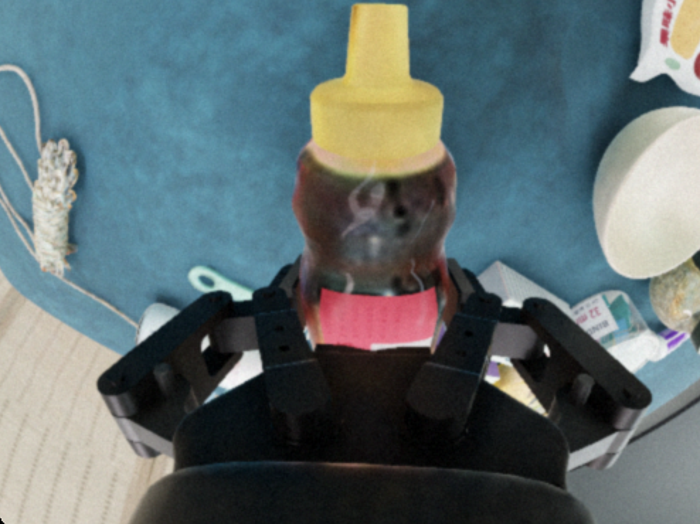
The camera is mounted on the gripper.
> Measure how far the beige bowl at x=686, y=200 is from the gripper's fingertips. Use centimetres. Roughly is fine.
23
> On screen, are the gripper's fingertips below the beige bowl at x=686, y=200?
yes
